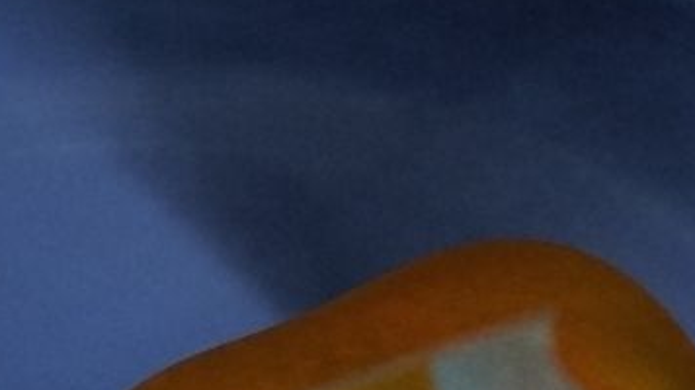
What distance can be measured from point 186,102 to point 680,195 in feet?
0.17

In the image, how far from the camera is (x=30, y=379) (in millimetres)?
156

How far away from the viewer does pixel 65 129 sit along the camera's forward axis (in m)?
0.14

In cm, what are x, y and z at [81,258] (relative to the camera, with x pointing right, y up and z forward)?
(-2.9, -0.7, 14.5)

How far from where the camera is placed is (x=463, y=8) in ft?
0.40

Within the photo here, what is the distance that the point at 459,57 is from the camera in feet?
0.42

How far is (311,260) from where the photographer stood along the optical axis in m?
0.14

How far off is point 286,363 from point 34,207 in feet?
0.19

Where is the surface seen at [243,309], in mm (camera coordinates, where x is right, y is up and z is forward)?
(-12, -13, 149)

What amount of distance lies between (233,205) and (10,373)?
3.8 cm

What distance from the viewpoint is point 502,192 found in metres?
0.14

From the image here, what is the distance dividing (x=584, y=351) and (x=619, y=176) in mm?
49

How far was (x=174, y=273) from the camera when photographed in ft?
0.48

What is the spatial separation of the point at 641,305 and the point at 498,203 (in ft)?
0.14

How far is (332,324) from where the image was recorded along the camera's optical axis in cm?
9.5

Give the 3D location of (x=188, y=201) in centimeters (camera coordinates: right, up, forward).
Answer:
(-1.7, -0.1, 14.0)

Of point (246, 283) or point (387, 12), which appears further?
point (246, 283)

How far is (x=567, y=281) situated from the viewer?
0.317 feet
